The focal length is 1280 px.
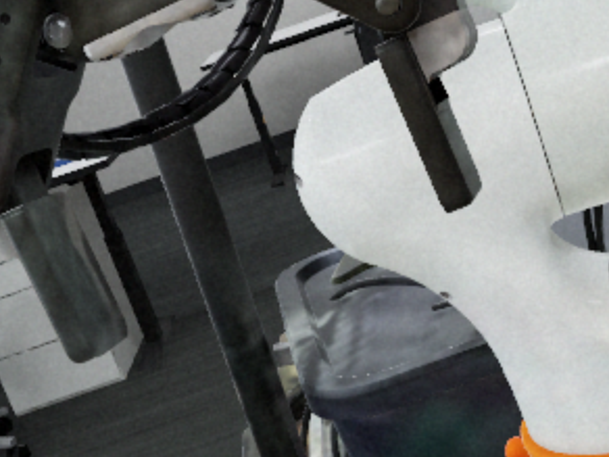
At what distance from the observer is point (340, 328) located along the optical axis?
1.029 metres

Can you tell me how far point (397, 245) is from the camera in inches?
25.28

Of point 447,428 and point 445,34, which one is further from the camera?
point 447,428

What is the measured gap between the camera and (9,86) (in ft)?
0.905

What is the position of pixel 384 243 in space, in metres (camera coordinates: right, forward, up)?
(0.040, 0.643, -0.007)

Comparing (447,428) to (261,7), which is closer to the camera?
(261,7)

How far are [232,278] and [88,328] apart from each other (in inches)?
23.33

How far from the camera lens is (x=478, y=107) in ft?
2.009

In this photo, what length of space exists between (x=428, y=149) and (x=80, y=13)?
8.0 cm

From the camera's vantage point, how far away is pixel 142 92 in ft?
2.796

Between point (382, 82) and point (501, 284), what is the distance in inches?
4.61

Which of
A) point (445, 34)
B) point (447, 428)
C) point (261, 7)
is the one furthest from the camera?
point (447, 428)

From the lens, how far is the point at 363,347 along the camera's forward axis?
0.969m

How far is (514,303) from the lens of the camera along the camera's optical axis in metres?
0.637

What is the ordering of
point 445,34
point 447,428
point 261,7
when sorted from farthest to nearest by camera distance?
point 447,428 → point 261,7 → point 445,34

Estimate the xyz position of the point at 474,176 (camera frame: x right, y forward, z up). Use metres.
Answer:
(0.037, 0.275, 0.011)

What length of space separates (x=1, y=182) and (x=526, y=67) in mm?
376

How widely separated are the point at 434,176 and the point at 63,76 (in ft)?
0.298

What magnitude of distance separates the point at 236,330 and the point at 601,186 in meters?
0.341

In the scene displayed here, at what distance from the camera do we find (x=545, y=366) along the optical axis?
65.2 centimetres

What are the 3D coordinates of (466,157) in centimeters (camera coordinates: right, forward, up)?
(3.5, 27.5, 1.5)

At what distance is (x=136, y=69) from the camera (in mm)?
848
